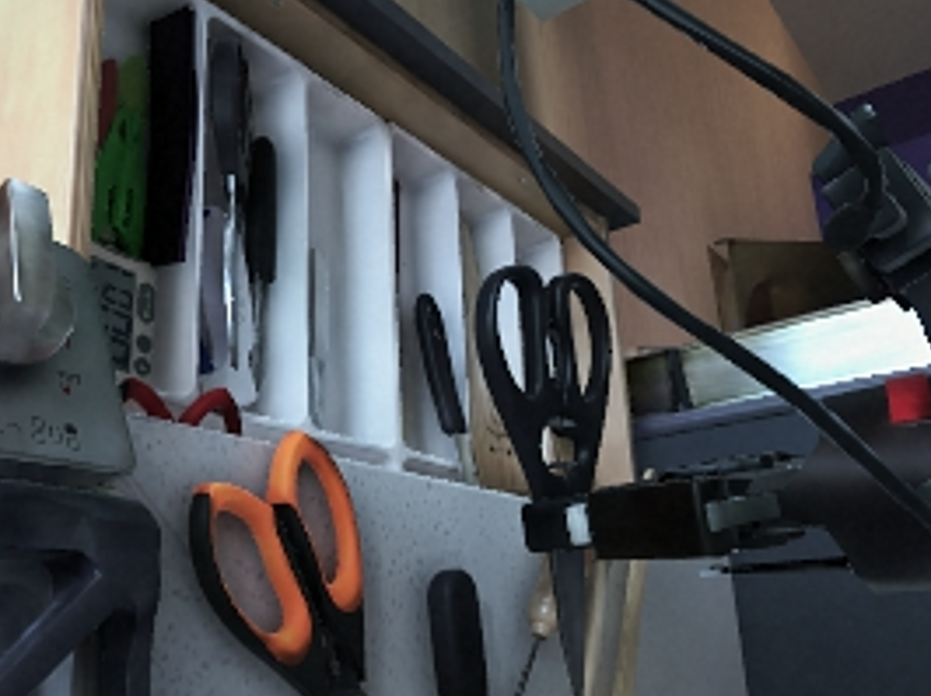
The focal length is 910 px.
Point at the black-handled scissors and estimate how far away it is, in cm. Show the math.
Location: (533, 414)
Edges: (542, 277), (542, 500)
Apparent span = 500 - 277 = 223 px
Actual span ≈ 10.0 cm
Distance = focal length × actual span / apparent span = 910 × 10.0 / 223 = 40.8 cm
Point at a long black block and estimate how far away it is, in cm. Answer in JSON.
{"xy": [176, 194], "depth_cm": 55.5}
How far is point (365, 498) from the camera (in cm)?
45.0
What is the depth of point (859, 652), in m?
0.763
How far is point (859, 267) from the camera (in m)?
0.299
